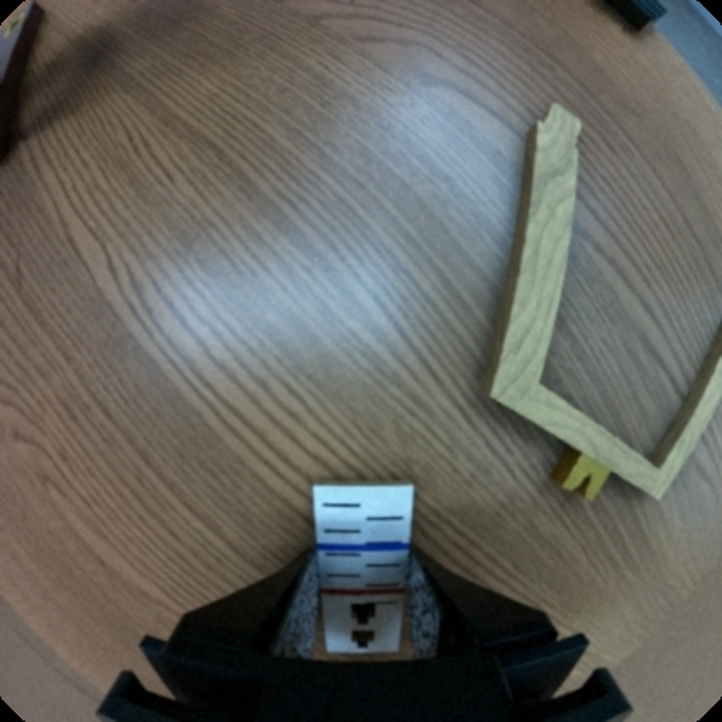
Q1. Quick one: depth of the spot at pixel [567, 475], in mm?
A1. 114 mm

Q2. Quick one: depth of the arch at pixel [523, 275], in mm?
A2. 106 mm

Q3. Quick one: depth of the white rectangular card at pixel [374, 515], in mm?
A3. 117 mm

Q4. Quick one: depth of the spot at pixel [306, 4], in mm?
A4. 104 mm

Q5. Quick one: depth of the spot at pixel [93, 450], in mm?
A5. 123 mm

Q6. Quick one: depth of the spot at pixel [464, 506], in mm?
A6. 126 mm

